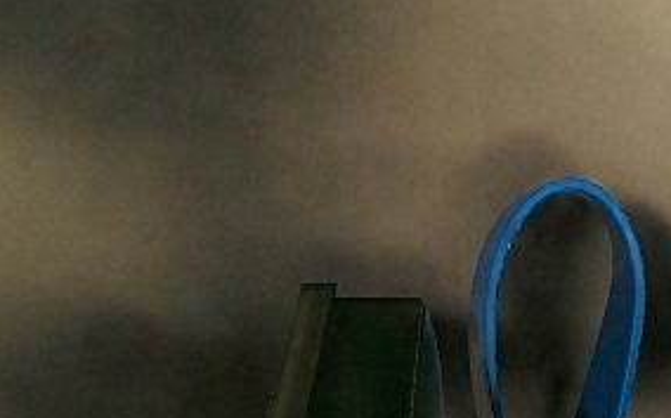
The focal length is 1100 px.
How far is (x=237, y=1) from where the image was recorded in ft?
0.476

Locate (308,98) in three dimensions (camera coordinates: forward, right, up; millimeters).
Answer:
(148, -3, 15)

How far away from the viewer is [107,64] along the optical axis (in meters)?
0.150

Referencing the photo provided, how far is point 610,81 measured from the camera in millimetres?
142

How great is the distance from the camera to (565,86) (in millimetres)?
143

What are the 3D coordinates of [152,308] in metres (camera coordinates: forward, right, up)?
(0.161, -0.026, -0.014)

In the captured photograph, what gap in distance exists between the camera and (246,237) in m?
0.156

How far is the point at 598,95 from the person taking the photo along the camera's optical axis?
14.3 cm

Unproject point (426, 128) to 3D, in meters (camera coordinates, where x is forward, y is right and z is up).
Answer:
(0.148, 0.012, 0.011)

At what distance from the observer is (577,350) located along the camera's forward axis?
156 millimetres

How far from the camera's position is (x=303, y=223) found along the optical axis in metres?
0.154

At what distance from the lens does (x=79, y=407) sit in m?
0.168

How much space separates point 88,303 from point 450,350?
0.169 feet

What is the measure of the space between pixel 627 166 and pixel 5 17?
8.4cm
